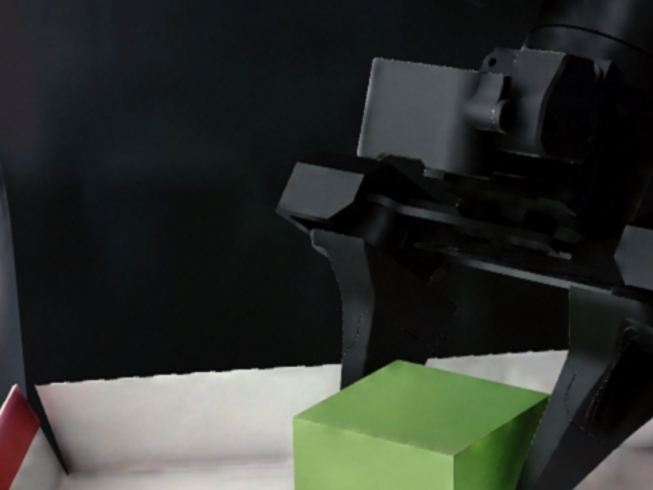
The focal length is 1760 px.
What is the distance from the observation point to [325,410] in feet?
1.842

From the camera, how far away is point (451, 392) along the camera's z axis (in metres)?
0.572

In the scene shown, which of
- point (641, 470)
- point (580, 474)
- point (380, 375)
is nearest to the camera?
point (580, 474)

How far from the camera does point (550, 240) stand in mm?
565

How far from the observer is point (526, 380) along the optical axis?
666 mm

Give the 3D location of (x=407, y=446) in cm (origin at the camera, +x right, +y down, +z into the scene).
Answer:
(2.5, 6.1, 53.3)

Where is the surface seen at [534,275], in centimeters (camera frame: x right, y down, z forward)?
(6.9, 1.0, 58.0)

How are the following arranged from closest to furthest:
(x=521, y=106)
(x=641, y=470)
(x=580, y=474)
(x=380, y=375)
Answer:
(x=521, y=106), (x=580, y=474), (x=380, y=375), (x=641, y=470)

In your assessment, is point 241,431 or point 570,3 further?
point 241,431

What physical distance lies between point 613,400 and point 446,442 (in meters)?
0.058

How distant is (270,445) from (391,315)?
0.093 metres

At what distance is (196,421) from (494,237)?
0.497ft

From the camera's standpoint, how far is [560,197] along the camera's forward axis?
0.549 metres

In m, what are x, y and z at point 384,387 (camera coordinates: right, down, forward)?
(0.019, 0.047, 0.578)

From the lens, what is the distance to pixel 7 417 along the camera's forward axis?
0.644 metres

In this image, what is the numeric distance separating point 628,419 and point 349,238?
0.113 m

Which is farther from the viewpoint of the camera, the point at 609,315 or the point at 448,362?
the point at 448,362

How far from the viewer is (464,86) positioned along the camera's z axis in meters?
0.522

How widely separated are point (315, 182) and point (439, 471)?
0.437 feet

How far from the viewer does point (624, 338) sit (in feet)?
1.755

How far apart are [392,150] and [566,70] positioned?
59 mm

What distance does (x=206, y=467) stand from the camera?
26.36 inches
